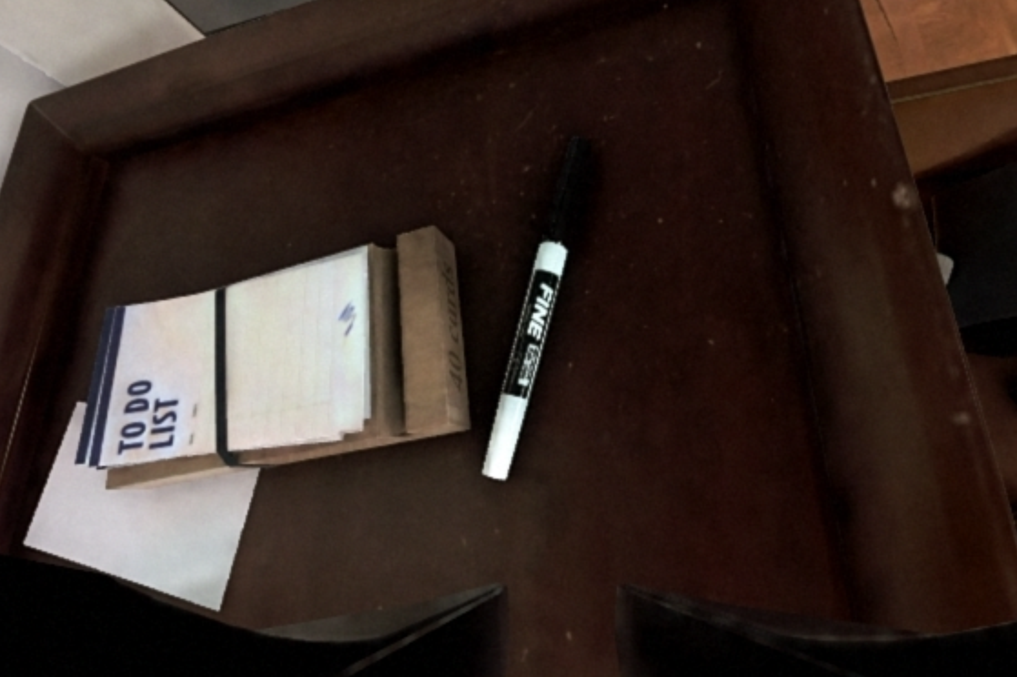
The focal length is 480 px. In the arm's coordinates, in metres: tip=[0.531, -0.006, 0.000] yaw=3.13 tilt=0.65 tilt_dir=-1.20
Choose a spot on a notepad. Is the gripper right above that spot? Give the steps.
Notepad: at (317, 350)
Going straight down, the gripper lands at: (618, 549)
Error right in the picture ≈ -0.110 m
Error up in the picture ≈ 0.070 m
Picture right, in the arm's axes = (cos(yaw), sin(yaw)) = (cos(3.13), sin(3.13)) = (-1.000, 0.012)
Picture up, in the arm's axes = (-sin(yaw), cos(yaw)) = (-0.012, -1.000)
Move = error right × picture right + error up × picture up = -0.110 × (-1.000, 0.012) + 0.070 × (-0.012, -1.000) = (0.109, -0.071) m
Goal = tip + move = (0.531, -0.006) + (0.109, -0.071) = (0.640, -0.077) m
Length of the move = √(0.109² + (-0.071)²) = 0.130 m
Lined up (within 0.02 m)? 0.130 ≥ 0.02, so no
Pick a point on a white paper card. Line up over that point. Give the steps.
White paper card: at (173, 559)
Going straight down, the gripper lands at: (618, 549)
Error right in the picture ≈ -0.190 m
Error up in the picture ≈ -0.010 m
Picture right, in the arm's axes = (cos(yaw), sin(yaw)) = (cos(3.13), sin(3.13)) = (-1.000, 0.012)
Picture up, in the arm's axes = (-sin(yaw), cos(yaw)) = (-0.012, -1.000)
Move = error right × picture right + error up × picture up = -0.190 × (-1.000, 0.012) + (-0.010) × (-0.012, -1.000) = (0.190, 0.008) m
Goal = tip + move = (0.531, -0.006) + (0.190, 0.008) = (0.721, 0.002) m
Length of the move = √(0.190² + 0.008²) = 0.190 m
Lined up already (within 0.02 m)? 0.190 ≥ 0.02, so no
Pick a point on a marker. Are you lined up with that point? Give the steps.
Marker: at (501, 426)
Going straight down, the gripper lands at: (618, 549)
Error right in the picture ≈ -0.038 m
Error up in the picture ≈ 0.041 m
Picture right, in the arm's axes = (cos(yaw), sin(yaw)) = (cos(3.13), sin(3.13)) = (-1.000, 0.012)
Picture up, in the arm's axes = (-sin(yaw), cos(yaw)) = (-0.012, -1.000)
Move = error right × picture right + error up × picture up = -0.038 × (-1.000, 0.012) + 0.041 × (-0.012, -1.000) = (0.038, -0.041) m
Goal = tip + move = (0.531, -0.006) + (0.038, -0.041) = (0.569, -0.047) m
Length of the move = √(0.038² + (-0.041)²) = 0.056 m
Lined up (within 0.02 m)? 0.056 ≥ 0.02, so no
